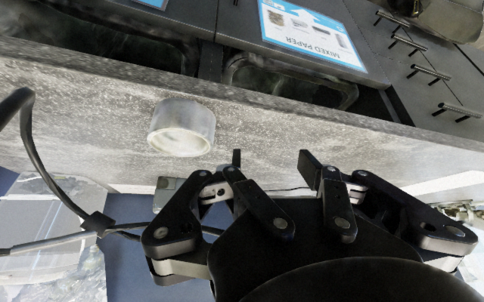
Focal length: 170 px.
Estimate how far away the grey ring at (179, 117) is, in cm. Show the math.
Actual size ≈ 8.3 cm
Edges: (151, 120), (213, 136)
Apparent size = √((213 - 151)² + (136 - 120)²) = 64 px
Depth = focal length · actual size / apparent size = 170 · 8.3 / 64 = 22.0 cm
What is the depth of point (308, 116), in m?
0.279
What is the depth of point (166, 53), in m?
0.788
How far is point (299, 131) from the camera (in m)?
0.310
